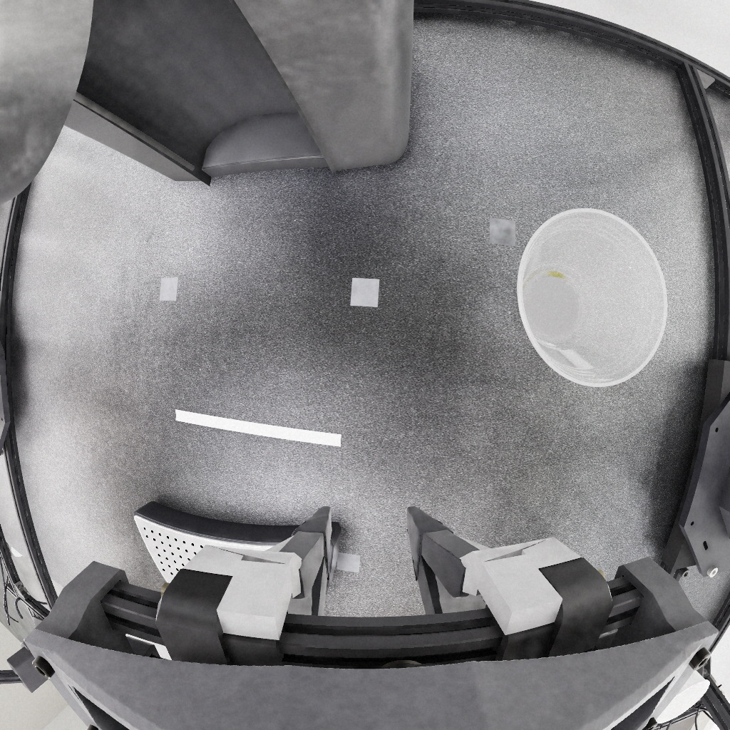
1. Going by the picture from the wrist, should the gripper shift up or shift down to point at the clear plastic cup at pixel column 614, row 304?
up
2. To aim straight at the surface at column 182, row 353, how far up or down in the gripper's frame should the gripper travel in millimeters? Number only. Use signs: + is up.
67
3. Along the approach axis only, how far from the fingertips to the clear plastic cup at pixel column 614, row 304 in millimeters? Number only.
59
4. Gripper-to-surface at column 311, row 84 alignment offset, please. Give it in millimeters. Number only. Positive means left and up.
(29, 208)
